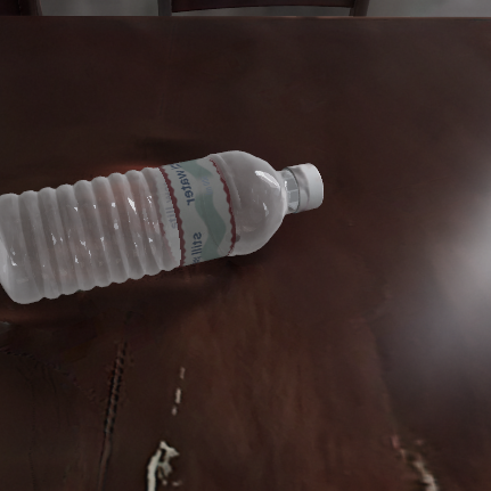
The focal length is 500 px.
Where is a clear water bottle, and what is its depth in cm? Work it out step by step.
Location: (123, 227)
Endpoints: (133, 169), (154, 274)
Size in pixels = √((154 - 133)² + (274 - 169)²) = 107 px
True size ≈ 6.1 cm
Depth = focal length · true size / size in pixels = 500 · 6.1 / 107 = 28.5 cm
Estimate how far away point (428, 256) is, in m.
0.32
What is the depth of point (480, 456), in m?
0.23
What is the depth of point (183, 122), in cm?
42.4
